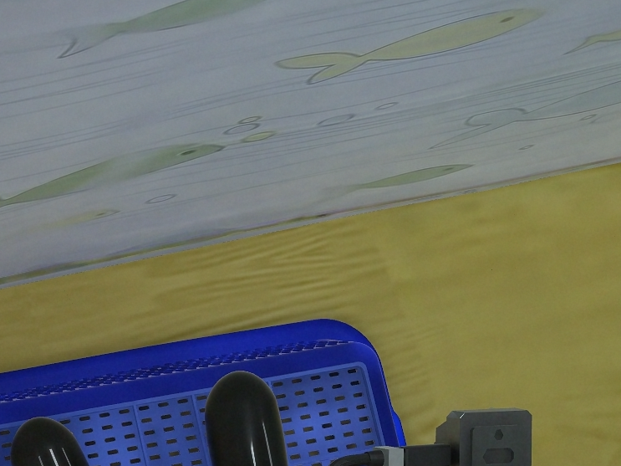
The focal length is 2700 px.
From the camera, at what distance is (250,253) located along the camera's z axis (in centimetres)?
171.2

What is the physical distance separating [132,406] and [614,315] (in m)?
0.38

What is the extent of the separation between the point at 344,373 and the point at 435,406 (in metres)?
0.14

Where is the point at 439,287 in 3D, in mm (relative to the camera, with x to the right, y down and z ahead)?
(83, 35, 1746)

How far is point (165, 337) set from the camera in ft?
5.51

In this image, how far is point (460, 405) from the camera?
1.73m

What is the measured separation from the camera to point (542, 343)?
175.9 centimetres

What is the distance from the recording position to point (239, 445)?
144.6 cm

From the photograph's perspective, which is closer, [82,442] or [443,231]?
[82,442]

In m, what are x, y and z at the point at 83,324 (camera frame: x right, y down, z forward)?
(-0.140, 0.056, 1.665)

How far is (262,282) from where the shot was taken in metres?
1.71

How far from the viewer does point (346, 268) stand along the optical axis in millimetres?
1730

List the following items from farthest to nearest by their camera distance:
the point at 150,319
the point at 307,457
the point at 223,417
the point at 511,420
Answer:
the point at 150,319
the point at 307,457
the point at 223,417
the point at 511,420

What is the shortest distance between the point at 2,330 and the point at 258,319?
16.5 centimetres

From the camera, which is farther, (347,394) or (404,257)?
(404,257)

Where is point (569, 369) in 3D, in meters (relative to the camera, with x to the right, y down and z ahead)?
(0.169, 0.089, 1.759)

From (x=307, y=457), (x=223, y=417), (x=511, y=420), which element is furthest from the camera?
(x=307, y=457)

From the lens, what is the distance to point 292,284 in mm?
1715

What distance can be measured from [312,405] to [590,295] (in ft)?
0.90

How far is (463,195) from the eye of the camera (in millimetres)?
1770

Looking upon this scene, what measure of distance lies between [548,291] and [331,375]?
0.541ft

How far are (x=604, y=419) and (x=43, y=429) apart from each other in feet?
1.43

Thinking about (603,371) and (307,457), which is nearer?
(307,457)
